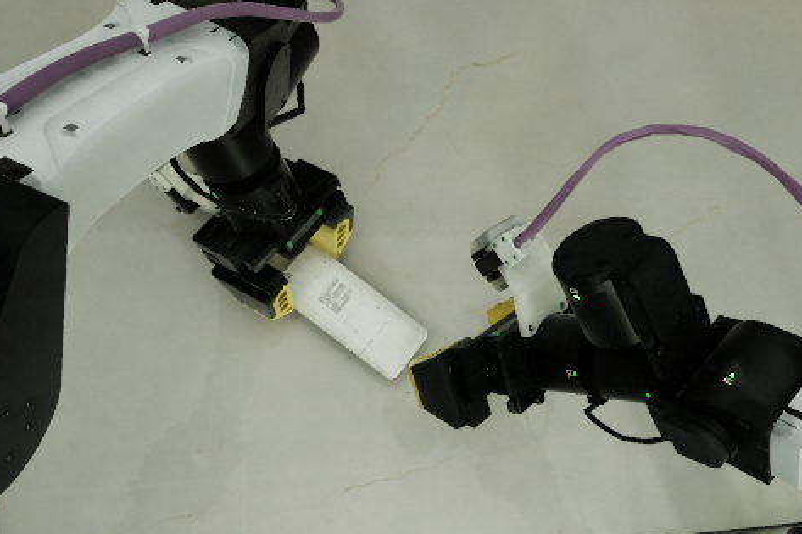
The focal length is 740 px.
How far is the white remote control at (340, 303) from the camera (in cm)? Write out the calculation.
Actual size ≈ 9.4 cm
Opposite edges: (290, 264), (378, 332)
Apparent size = √((378 - 290)² + (332 - 264)²) = 111 px
Depth = focal length × actual size / apparent size = 740 × 9.4 / 111 = 62.7 cm
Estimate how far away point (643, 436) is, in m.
0.697
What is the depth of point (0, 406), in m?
0.259
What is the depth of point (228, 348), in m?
0.621
